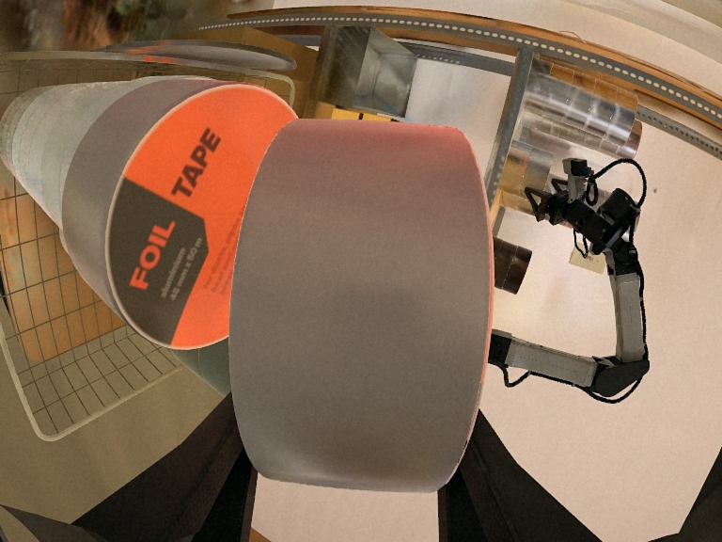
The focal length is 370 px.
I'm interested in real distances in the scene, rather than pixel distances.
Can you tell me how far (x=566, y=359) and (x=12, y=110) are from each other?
3.173 ft

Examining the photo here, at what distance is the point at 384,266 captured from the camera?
69 millimetres

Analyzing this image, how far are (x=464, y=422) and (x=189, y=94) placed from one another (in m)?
0.13

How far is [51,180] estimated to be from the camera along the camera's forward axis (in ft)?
0.52

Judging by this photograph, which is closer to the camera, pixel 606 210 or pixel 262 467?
pixel 262 467

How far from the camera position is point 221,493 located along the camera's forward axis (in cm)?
8.0

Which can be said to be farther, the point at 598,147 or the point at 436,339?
the point at 598,147

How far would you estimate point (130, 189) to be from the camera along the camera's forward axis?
0.10 meters

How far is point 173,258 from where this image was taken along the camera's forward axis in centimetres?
13.5

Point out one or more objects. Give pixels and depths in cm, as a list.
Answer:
- silver tape roll (396, 247): 7.0 cm
- grey metal bin (353, 72): 78.9 cm
- wire basket (47, 438): 35.0 cm

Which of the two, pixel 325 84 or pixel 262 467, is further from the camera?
pixel 325 84

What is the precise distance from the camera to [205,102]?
11.8cm

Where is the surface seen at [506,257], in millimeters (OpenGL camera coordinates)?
(386, 36, -919)

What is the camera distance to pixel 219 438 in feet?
0.23

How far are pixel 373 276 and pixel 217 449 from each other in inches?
1.88

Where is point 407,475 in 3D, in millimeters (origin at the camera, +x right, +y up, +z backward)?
(11, -49, -78)

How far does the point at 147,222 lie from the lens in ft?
0.38

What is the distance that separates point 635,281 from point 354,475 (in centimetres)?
74.1
